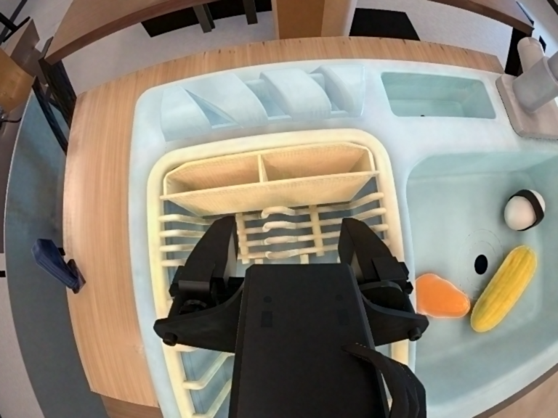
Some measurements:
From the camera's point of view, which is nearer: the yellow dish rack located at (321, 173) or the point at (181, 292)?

the point at (181, 292)

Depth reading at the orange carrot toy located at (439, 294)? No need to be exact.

about 14 cm

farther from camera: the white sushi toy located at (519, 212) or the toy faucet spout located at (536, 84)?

the white sushi toy

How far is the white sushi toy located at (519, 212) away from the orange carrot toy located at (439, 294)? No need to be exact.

about 11 cm

